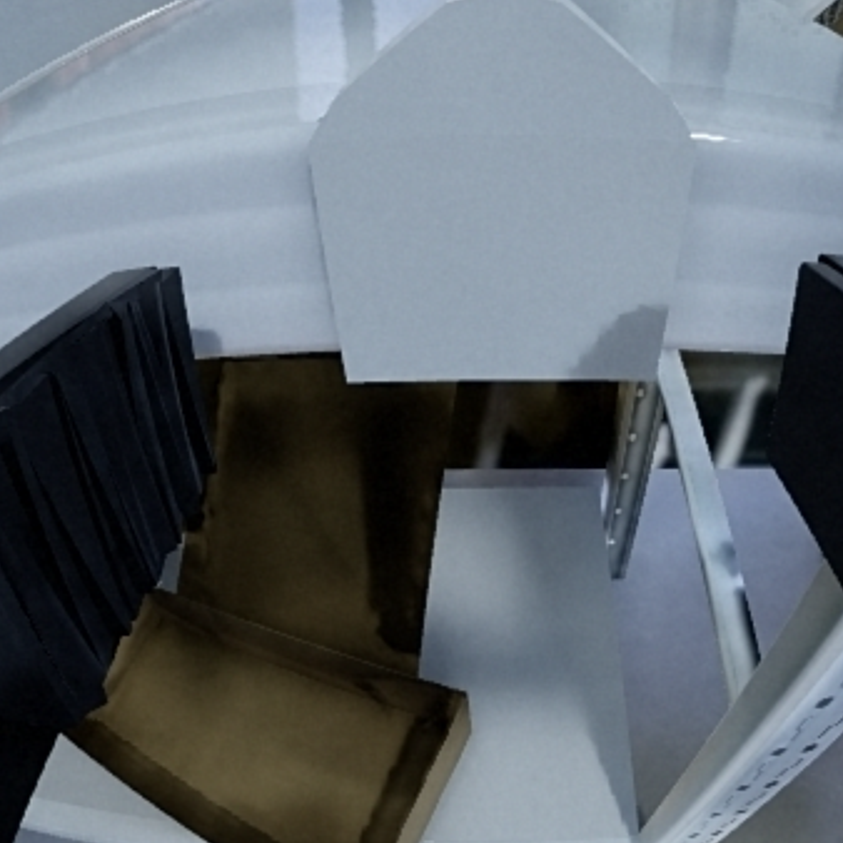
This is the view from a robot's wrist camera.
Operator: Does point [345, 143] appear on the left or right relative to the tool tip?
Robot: Left.
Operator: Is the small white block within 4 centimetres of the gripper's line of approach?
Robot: Yes.
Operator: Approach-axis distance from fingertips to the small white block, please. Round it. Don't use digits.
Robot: Four centimetres.
